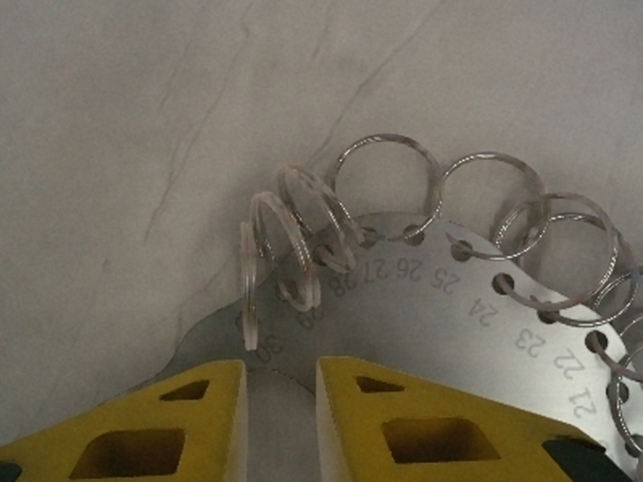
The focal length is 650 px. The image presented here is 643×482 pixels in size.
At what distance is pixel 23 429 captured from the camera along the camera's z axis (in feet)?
0.40

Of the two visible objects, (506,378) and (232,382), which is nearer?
(232,382)

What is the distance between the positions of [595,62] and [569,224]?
3.6 cm

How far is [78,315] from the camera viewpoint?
4.92 inches

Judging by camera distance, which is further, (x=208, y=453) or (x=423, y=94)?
(x=423, y=94)

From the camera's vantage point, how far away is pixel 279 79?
13.4 centimetres

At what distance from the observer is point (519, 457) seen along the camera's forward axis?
0.06m

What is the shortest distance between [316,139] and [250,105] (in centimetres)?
1.6

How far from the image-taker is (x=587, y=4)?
138 millimetres

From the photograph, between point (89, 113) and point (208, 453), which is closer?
point (208, 453)

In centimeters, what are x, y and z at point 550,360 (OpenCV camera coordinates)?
(4.2, 2.2, 12.0)

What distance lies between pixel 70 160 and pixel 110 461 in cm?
7.7

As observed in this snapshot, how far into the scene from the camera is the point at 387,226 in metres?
0.12

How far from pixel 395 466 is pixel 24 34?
121 mm

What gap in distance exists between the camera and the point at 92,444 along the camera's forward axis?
0.07 meters

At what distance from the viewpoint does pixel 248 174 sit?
0.13 m

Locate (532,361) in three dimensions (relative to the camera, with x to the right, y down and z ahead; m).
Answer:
(0.039, 0.022, 0.120)

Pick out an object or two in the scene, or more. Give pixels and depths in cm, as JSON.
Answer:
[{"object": "grey metal plate", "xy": [439, 316], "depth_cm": 12.2}]
